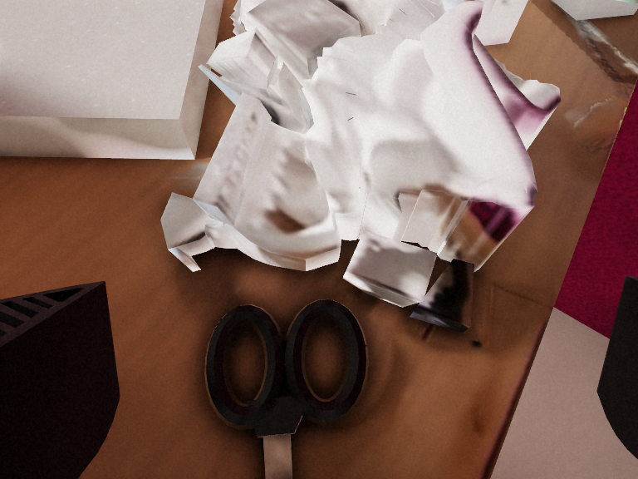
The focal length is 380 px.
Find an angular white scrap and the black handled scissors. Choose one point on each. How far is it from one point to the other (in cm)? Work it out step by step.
Angular white scrap: at (228, 167), depth ≈ 16.5 cm
Black handled scissors: at (281, 372), depth ≈ 14.8 cm
Difference in the image plane ≈ 8.6 cm
Depth difference = 16.5 - 14.8 = 1.7 cm
Distance = √(difference in the image plane² + depth difference²) = √(8.6² + 1.7²) = 8.8 cm
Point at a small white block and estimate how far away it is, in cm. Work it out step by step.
Pixel: (377, 259)
Opposite edges: (351, 258), (428, 282)
Apparent size = √((428 - 351)² + (282 - 258)²) = 81 px
Real size ≈ 3.4 cm
Depth = focal length × real size / apparent size = 380 × 3.4 / 81 = 16.0 cm
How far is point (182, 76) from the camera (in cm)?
20.1
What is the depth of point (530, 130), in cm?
16.6
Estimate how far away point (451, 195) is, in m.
0.150
